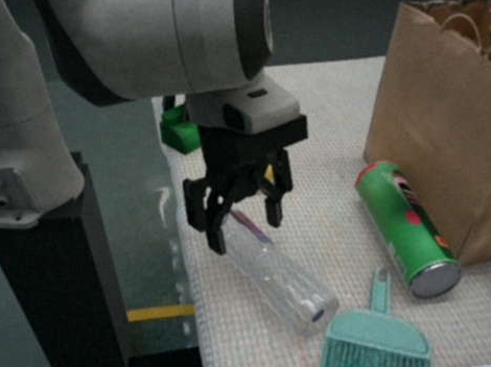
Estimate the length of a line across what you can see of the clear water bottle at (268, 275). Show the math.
Actual size: about 5.4 cm
Opposite edges: (257, 287), (288, 256)
Size in the image = sqrt((288 - 257)^2 + (287 - 256)^2) = 44 px
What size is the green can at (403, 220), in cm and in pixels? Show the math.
Actual size: about 21.8 cm
Opposite edges: (373, 163), (443, 295)
Size in the image = sqrt((443 - 373)^2 + (295 - 163)^2) = 149 px
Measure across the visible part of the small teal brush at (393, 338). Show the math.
Actual size: about 11.9 cm
Opposite edges: (330, 322), (431, 348)
Size in the image = sqrt((431 - 330)^2 + (348 - 322)^2) = 104 px
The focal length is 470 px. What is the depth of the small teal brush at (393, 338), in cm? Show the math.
Depth = focal length * actual size / size in the image = 470 * 11.9 / 104 = 53.8 cm
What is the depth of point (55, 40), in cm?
35.0
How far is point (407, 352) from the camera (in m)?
0.54
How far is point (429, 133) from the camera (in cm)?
65.0
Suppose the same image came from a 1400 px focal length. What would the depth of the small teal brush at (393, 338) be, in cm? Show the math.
Depth = focal length * actual size / size in the image = 1400 * 11.9 / 104 = 160.2 cm
